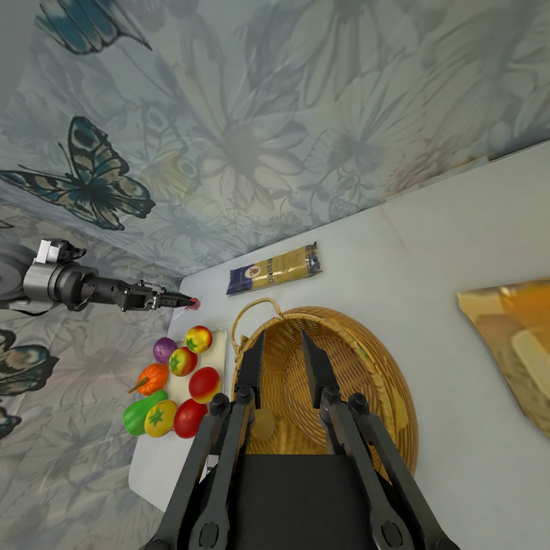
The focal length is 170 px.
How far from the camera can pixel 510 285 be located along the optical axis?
0.229 meters

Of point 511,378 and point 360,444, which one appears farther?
point 511,378

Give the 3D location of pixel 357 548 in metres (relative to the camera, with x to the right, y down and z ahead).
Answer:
(0.024, 0.080, 0.051)

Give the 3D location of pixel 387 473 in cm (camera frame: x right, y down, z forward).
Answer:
(4.2, 7.3, 6.5)

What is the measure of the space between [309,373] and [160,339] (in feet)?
1.869

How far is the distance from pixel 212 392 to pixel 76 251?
39.6 cm

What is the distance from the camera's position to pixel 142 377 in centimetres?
50.7

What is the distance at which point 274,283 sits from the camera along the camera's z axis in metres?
0.448

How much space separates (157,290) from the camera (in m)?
0.379

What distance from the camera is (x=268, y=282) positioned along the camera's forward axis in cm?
45.4

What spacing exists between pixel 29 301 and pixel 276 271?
44.5 centimetres

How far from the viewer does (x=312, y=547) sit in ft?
0.169

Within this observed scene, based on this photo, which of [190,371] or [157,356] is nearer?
[190,371]

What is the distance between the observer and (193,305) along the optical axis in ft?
1.256

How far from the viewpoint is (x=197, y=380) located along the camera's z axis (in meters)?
0.378

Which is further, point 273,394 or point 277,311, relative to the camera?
point 273,394

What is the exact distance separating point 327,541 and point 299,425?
316 mm
